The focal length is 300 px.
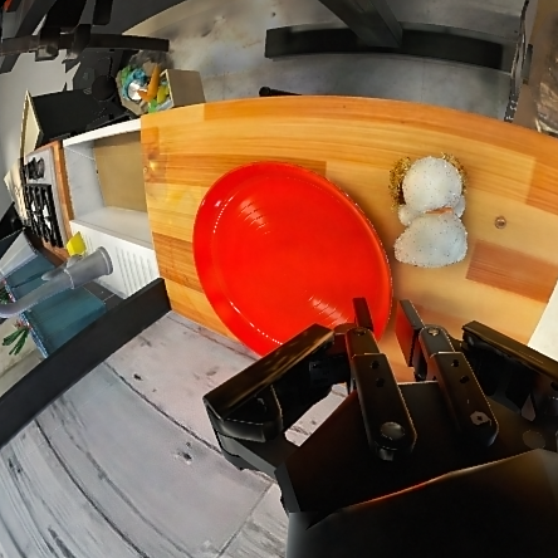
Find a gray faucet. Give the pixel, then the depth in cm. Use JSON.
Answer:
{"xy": [4, 268], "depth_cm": 26.3}

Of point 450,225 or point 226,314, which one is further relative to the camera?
point 226,314

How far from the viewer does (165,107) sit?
81.3 cm

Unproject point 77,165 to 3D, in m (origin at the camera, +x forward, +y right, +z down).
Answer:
(0.476, -0.412, -0.226)

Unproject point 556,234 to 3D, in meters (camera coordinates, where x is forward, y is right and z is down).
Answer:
(0.121, 0.165, -0.030)

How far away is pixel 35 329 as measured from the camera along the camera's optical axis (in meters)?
0.317

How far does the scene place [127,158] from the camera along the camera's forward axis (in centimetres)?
44.9

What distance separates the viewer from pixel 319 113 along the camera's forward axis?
0.176 meters

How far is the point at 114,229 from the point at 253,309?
304mm

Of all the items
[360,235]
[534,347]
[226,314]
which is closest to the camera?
[360,235]

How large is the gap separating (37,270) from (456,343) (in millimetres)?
714

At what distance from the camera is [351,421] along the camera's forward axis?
2.97 inches

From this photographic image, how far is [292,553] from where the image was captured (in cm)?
4.1

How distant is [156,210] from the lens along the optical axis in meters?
0.314

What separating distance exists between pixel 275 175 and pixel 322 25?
2.168 ft

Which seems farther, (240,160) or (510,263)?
(240,160)

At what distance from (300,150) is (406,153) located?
2.89 inches

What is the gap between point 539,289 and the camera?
0.139m
